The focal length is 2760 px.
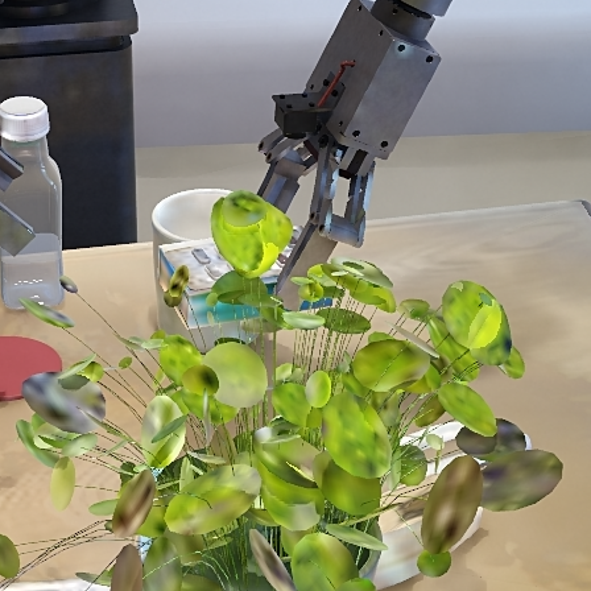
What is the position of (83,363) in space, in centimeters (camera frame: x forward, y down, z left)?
(164.8, 4.0, 12.6)

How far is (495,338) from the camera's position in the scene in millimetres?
1647

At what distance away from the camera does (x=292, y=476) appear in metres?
1.608

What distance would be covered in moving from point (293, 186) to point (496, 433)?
15.44 inches

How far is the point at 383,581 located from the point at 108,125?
2.245 feet

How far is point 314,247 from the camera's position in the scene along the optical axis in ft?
6.152

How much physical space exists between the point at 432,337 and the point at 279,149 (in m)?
0.251

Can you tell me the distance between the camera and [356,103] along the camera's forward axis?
6.061ft

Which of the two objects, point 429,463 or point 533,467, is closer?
point 533,467

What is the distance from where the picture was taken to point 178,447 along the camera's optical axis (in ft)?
5.301

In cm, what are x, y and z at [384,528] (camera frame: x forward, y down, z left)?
(185.8, 15.7, -6.0)

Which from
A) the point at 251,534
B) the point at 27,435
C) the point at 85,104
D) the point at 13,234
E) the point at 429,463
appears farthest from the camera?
the point at 85,104

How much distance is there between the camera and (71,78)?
2354mm

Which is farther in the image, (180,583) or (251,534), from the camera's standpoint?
(180,583)

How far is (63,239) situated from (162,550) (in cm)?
85.1

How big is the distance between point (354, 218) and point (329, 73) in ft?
0.336

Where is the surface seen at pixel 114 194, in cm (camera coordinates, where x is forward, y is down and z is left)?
(241.5, -8.8, 15.8)

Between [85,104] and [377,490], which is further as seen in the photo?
[85,104]

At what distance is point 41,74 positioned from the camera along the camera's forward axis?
2.347 m

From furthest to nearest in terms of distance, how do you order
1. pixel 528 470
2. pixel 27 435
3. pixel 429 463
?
pixel 429 463 → pixel 27 435 → pixel 528 470

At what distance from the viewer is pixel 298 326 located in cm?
168.9

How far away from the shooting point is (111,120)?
7.809 feet

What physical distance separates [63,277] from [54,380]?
11.5 centimetres
